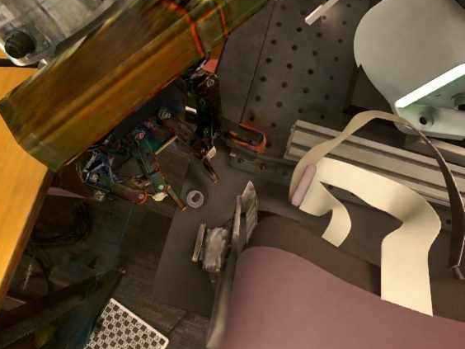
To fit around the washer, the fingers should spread 1 inch.
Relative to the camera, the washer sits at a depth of 14 inches.
